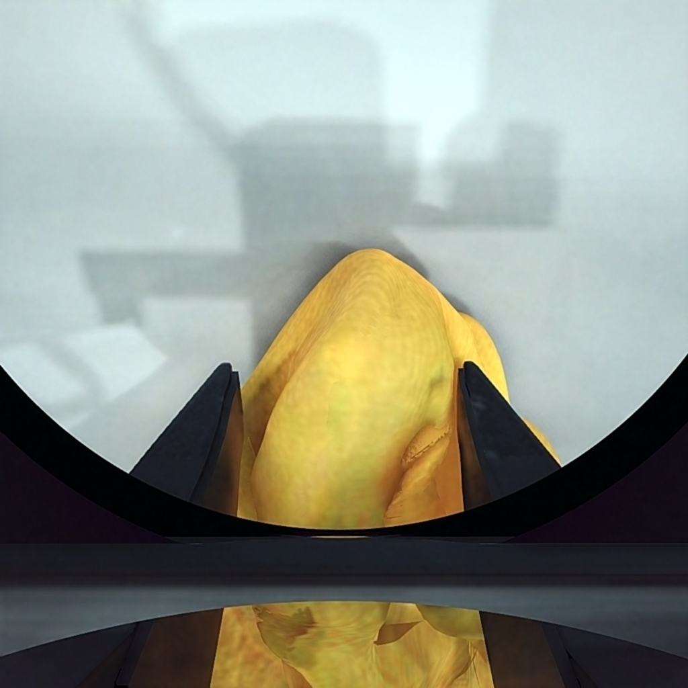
The distance between the lens and the surface at (654, 369) is 15.4cm.
Seen from the camera, the surface at (278, 11) lies at a depth of 10.8cm.
Looking through the camera, the surface at (100, 54) is about 11.3cm away.
The distance separating the surface at (605, 378) and the surface at (654, 369) is roughly 1.0cm.
In this image, the depth of the surface at (605, 378) is roughly 15.5cm.
